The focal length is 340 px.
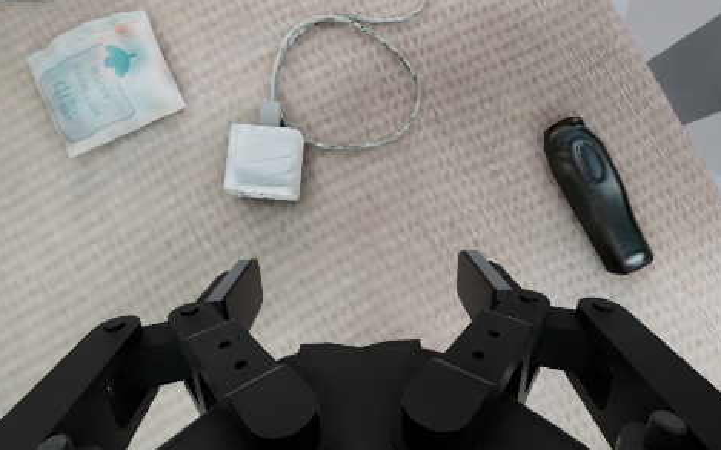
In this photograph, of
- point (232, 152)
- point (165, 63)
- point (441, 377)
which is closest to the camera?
point (441, 377)

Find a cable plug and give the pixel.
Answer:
(272,119)

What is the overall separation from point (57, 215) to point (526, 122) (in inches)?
15.13

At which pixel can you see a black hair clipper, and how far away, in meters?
(575, 160), 0.252 meters

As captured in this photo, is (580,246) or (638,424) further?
(580,246)

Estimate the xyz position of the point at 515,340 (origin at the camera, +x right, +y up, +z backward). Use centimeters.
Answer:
(3.5, -2.6, -7.5)

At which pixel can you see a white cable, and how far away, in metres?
(285, 46), 0.270 metres

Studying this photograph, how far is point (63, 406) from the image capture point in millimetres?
68

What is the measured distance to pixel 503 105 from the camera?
0.28 meters

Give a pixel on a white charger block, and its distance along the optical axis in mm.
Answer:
[254, 163], 248 mm

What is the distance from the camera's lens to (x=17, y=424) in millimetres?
64

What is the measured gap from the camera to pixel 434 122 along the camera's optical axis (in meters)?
0.28

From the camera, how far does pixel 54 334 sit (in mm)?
261

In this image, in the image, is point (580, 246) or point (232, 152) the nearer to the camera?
point (232, 152)

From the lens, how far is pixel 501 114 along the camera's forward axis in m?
0.28

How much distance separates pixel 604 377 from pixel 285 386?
3.59 inches

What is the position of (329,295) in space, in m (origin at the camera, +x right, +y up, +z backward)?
(-0.024, -0.056, -0.267)

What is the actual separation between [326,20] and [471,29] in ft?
0.40

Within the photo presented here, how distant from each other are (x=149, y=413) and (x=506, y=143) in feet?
1.16

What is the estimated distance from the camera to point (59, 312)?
26.3 centimetres

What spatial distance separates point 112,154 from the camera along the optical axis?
0.27 metres
